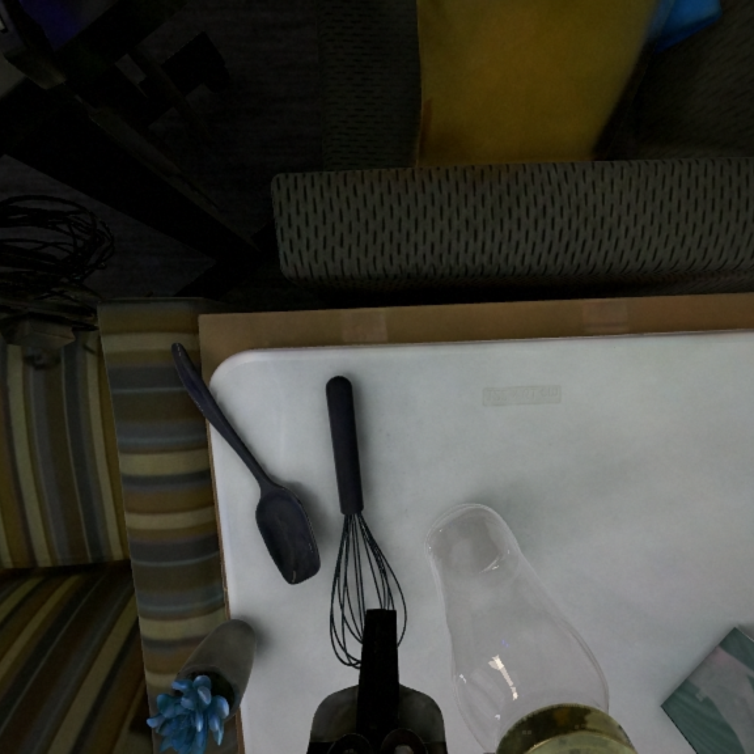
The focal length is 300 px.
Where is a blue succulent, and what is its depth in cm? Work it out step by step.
Location: (182, 716)
Endpoints: (178, 673), (239, 705)
Size in pixels = sqrt((239 - 178)**2 + (705 - 673)**2) = 69 px
Actual size ~ 5.9 cm
Depth = focal length * actual size / size in pixels = 300 * 5.9 / 69 = 25.7 cm
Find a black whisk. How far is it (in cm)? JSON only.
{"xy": [348, 469], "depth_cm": 26.1}
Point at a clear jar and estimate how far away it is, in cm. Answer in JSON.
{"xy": [507, 617], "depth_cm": 17.2}
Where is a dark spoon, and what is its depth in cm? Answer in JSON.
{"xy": [291, 521], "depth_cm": 28.9}
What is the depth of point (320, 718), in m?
0.081
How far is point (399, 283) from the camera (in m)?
0.362
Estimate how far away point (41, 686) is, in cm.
40.1
